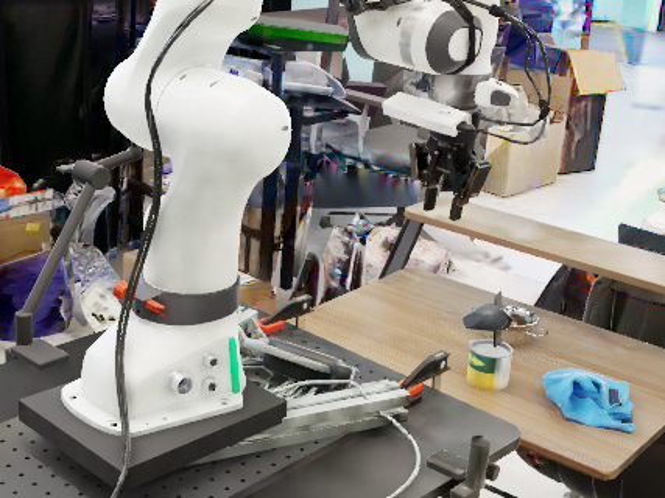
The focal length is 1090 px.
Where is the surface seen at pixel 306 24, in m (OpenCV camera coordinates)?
(-0.086, -0.728, 3.511)

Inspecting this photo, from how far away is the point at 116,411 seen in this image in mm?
1212

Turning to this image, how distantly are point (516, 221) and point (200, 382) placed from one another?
950mm

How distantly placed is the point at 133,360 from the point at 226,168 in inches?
9.82

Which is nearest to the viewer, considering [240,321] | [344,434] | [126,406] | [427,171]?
[126,406]

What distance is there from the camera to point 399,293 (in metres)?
2.000

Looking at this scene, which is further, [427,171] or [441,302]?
[441,302]

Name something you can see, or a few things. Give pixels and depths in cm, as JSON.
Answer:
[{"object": "corn can", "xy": [497, 380], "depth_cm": 165.1}, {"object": "blue cloth", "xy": [580, 400], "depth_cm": 159.8}]

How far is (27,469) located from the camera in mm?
1224

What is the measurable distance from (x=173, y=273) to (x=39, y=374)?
355 millimetres

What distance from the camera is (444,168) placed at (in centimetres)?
163.4

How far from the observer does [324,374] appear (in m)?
1.426

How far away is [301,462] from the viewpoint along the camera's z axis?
1.293 metres

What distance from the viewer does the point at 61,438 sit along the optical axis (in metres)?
1.200

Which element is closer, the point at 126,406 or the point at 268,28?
the point at 126,406

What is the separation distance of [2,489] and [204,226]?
0.362 meters

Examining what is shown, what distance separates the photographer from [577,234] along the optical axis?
199.1 centimetres

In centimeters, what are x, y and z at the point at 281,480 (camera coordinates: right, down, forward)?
(-6.0, 26.9, 126.5)
